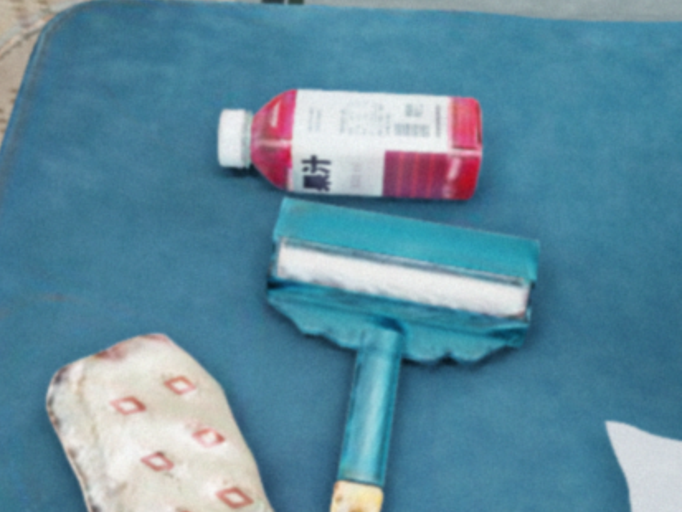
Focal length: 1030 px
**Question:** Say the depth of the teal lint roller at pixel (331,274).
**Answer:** The image puts the teal lint roller at pixel (331,274) at a depth of 0.660 m.

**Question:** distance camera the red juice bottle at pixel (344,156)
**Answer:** The distance between the lens and the red juice bottle at pixel (344,156) is 0.698 m.

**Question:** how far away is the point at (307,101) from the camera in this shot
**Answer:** The camera depth at the point at (307,101) is 0.714 m.

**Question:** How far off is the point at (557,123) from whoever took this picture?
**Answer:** The estimated depth of the point at (557,123) from the camera is 0.781 m.

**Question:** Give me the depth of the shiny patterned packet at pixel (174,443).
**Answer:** The shiny patterned packet at pixel (174,443) has a depth from the camera of 0.599 m.

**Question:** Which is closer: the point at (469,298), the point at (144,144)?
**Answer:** Between the point at (469,298) and the point at (144,144), the one closer to the camera is the point at (469,298).

